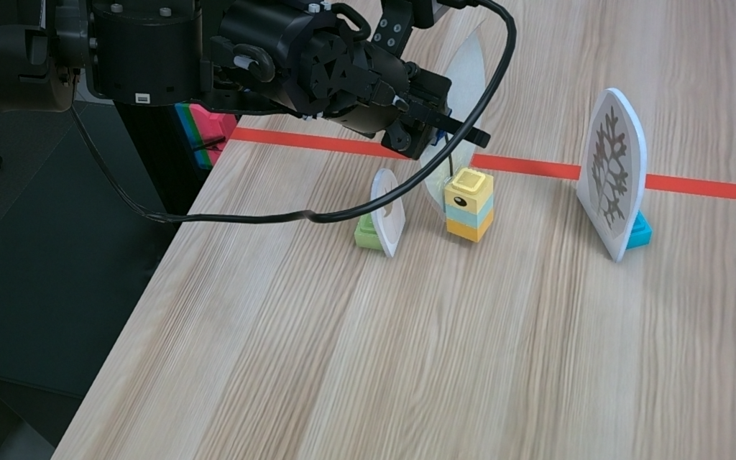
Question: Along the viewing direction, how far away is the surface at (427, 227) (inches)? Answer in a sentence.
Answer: From the lens, the surface at (427, 227) is about 28.1 in away.

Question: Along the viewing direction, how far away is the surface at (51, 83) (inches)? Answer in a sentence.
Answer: From the lens, the surface at (51, 83) is about 15.0 in away.

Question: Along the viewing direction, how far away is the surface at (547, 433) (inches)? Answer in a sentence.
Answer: From the lens, the surface at (547, 433) is about 22.4 in away.

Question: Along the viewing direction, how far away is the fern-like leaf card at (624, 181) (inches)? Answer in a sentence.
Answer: From the lens, the fern-like leaf card at (624, 181) is about 23.7 in away.

